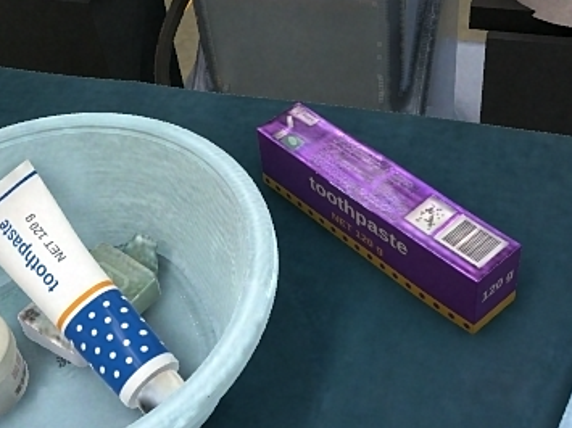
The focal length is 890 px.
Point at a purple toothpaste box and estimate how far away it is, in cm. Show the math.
Position in the image: (398, 234)
Edge pixels: (256, 129), (513, 300)
Span in the image = √((513 − 256)² + (300 − 129)²) = 309 px
True span ≈ 19.6 cm
Distance = focal length × true span ÷ span in the image = 890 × 19.6 ÷ 309 = 56.5 cm
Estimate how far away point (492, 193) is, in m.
0.592
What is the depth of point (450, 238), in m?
0.505
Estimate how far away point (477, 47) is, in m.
1.282
